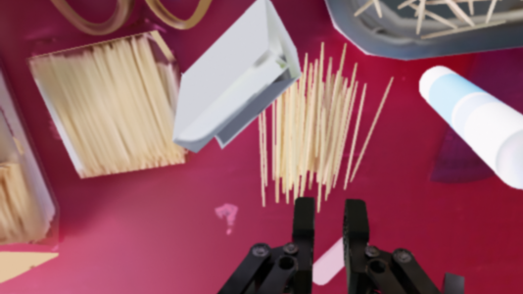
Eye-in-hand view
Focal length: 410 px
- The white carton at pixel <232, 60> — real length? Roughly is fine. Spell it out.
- Five centimetres.
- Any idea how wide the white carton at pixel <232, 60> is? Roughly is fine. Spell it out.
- Three centimetres.
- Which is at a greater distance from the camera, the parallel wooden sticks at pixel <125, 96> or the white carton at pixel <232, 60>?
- The parallel wooden sticks.
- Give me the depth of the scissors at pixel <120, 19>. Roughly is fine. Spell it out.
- Twenty-one centimetres.
